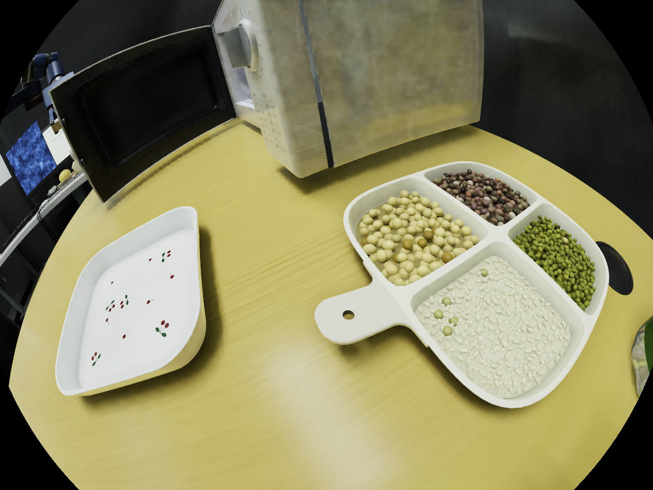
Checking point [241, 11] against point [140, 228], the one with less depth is point [241, 11].
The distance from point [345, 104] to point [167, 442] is 25.2cm.
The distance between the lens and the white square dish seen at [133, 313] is 13.0cm.
